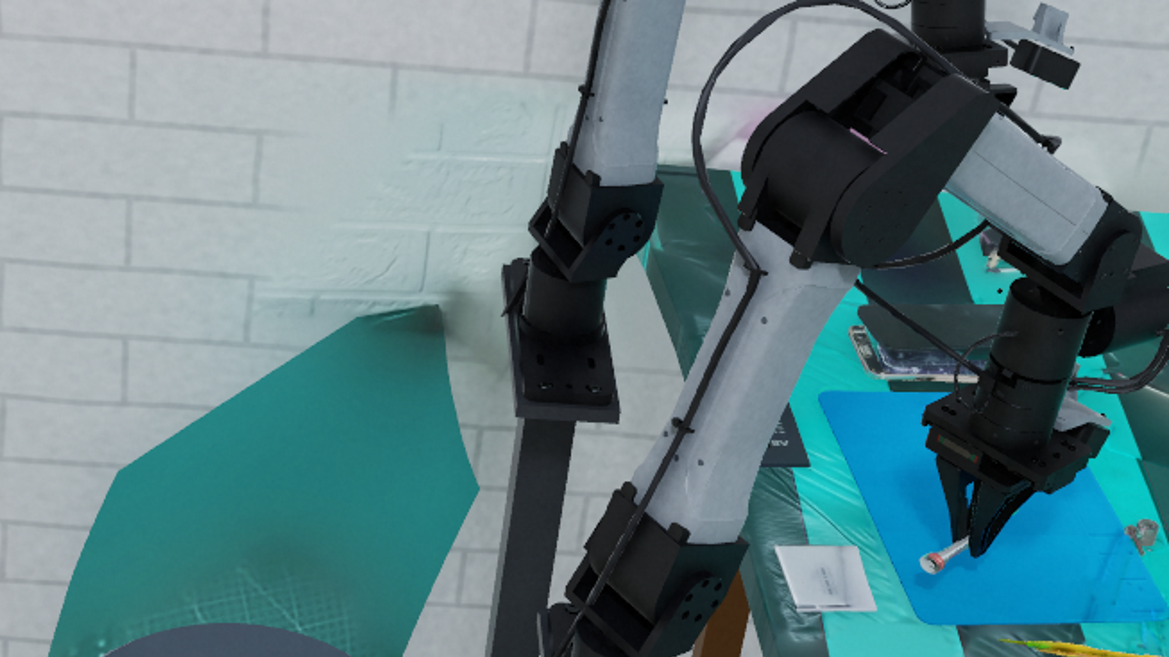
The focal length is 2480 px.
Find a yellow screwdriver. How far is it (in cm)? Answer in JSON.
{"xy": [1107, 654], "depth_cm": 171.8}
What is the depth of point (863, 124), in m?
1.469
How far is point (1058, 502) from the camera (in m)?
1.873
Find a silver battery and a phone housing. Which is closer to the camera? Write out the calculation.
Silver battery: pixel (831, 566), depth ≈ 177.3 cm
Phone housing: pixel (861, 348), depth ≈ 201.8 cm
Compare the depths: 177.3 < 201.8
Closer: silver battery
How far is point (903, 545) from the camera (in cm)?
180.6
